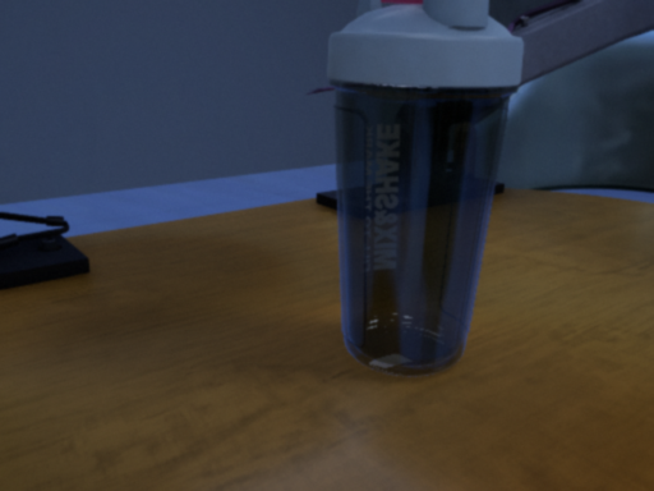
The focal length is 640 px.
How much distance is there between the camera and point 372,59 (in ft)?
0.873

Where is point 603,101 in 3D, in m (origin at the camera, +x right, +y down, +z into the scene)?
(0.478, -0.248, 1.099)

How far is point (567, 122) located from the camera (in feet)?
3.667

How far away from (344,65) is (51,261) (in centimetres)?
26.8

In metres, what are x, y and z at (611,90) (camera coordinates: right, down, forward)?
(0.488, -0.266, 1.093)

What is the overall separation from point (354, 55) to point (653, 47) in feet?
3.214

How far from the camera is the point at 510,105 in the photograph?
1.078 m

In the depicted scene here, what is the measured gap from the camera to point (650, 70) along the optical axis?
1.064 metres

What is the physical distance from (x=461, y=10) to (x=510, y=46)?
1.07 inches

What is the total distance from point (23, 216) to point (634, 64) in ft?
3.268

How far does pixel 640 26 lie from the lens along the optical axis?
61.8cm

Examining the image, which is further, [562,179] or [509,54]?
[562,179]

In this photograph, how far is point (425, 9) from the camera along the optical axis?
26.7 centimetres

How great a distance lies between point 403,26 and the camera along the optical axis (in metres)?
0.264

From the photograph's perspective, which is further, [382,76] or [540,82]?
[540,82]

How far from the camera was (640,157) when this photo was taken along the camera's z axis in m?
1.086

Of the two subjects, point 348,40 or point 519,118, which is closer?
point 348,40
